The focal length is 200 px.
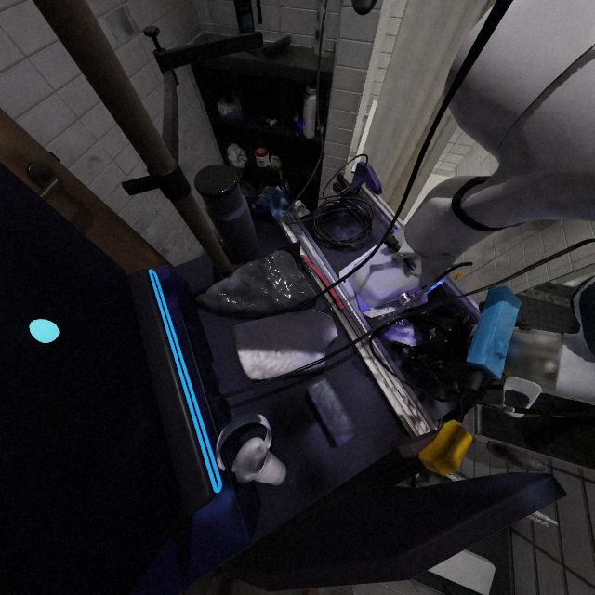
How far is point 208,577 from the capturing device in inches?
11.20

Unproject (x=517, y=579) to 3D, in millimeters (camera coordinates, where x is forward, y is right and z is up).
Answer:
(630, 698, -896)

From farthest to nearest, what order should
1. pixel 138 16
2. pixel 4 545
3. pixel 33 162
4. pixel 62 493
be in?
pixel 138 16 > pixel 33 162 > pixel 62 493 > pixel 4 545

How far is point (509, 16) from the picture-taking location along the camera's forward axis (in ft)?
0.59

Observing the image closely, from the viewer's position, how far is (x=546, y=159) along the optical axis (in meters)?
0.18

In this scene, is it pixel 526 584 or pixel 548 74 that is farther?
pixel 526 584

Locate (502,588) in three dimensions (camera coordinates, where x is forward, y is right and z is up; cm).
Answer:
(62.5, 64.6, -91.6)

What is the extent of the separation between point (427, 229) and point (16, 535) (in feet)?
1.57

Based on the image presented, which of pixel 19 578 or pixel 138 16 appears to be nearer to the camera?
pixel 19 578

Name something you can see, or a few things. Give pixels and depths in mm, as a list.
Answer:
- small box [339,431]: 314 mm
- water bottle [218,200]: 354 mm

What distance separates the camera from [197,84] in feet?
3.71

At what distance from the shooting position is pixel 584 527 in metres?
0.53

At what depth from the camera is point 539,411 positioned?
0.703 ft

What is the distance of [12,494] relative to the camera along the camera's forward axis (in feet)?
0.37

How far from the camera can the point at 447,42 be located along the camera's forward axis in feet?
2.50

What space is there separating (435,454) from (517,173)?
15.20 inches

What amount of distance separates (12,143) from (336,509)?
3.586 feet

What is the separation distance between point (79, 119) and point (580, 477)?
1.99 meters
